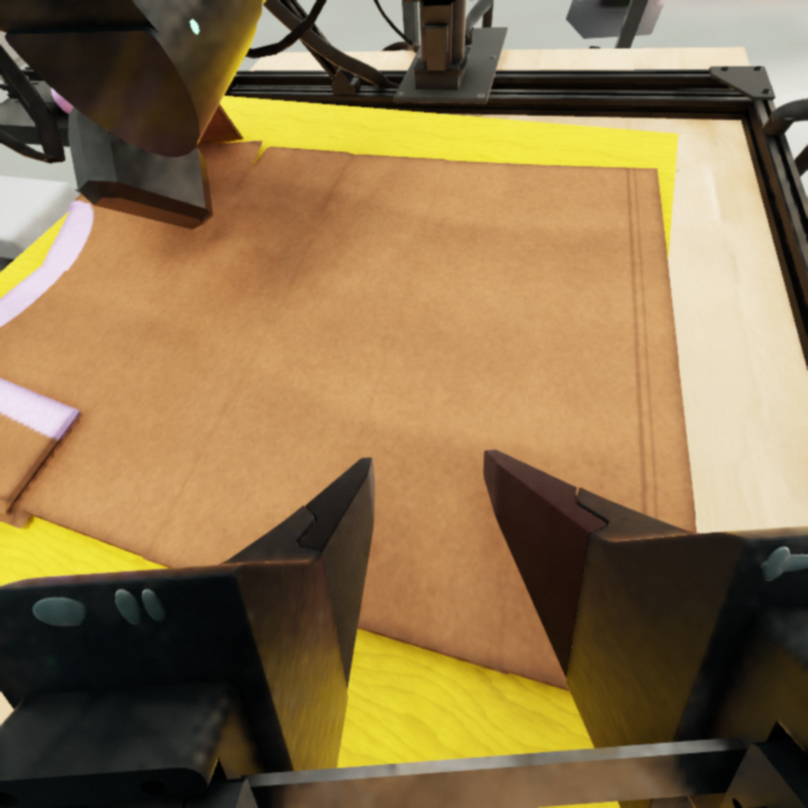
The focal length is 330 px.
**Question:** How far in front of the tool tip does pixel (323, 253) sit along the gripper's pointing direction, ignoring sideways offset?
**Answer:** 13.9 cm more.

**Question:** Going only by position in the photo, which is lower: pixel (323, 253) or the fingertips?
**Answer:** The fingertips are lower in the photo.

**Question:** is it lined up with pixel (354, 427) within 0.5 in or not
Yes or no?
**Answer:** no

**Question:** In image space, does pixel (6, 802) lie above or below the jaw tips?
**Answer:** Pixel (6, 802) appears below the jaw tips in the picture.

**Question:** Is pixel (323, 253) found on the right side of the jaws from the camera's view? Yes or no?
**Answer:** no

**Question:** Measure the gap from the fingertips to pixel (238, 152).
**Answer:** The gap is 31.5 cm.

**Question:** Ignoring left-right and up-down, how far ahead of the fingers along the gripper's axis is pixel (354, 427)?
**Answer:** Something like 5.1 cm.

